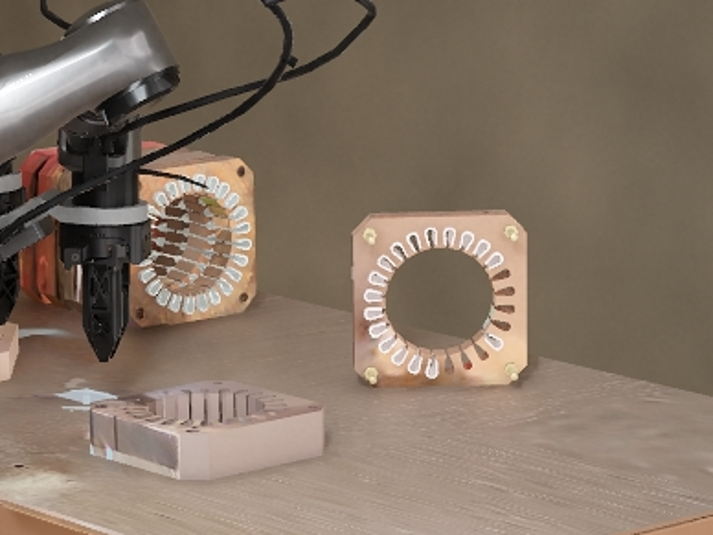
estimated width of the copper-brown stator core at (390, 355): 13 centimetres
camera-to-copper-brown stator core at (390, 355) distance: 268 centimetres
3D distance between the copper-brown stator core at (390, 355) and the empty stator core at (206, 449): 30 centimetres
